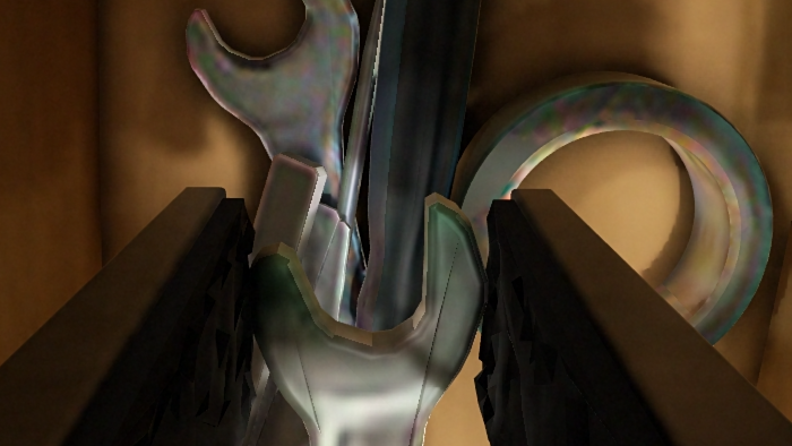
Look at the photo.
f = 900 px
- What move in the gripper's own frame would carry the fingertips to the open end wrench located at 309,127? Use centimeters. Answer in a sentence.
- Along the gripper's own axes, the open end wrench located at 309,127 is offset from the fingertips by 1.0 cm to the left, 0.7 cm up and 6.5 cm forward.
